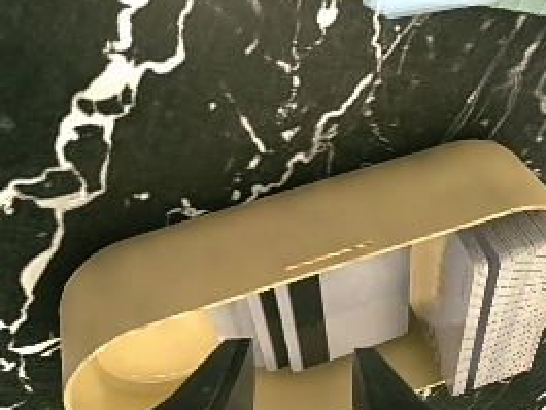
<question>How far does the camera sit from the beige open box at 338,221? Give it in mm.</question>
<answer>Approx. 230 mm</answer>
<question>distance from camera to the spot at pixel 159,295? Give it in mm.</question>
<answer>Approx. 217 mm</answer>
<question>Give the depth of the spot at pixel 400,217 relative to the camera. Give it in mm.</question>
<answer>Approx. 228 mm</answer>
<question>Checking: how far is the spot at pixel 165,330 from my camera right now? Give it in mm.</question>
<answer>Approx. 282 mm</answer>
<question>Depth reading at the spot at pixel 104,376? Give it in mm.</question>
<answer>Approx. 284 mm</answer>
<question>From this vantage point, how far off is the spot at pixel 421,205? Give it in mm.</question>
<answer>Approx. 231 mm</answer>
